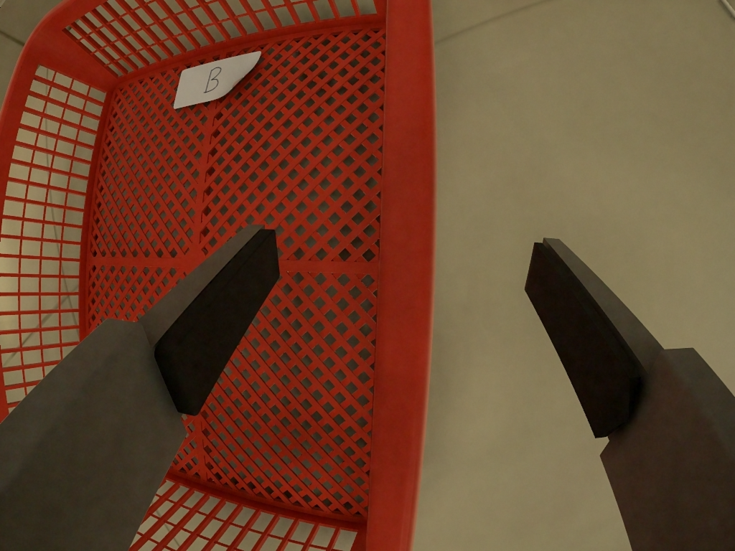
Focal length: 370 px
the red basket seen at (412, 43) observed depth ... 8.6 centimetres.
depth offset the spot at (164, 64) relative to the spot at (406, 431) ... 12.4 centimetres.
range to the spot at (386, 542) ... 8.5 centimetres.
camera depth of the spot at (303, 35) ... 18.8 centimetres.
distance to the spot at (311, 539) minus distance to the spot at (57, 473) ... 13.9 centimetres.
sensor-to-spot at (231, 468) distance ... 19.2 centimetres.
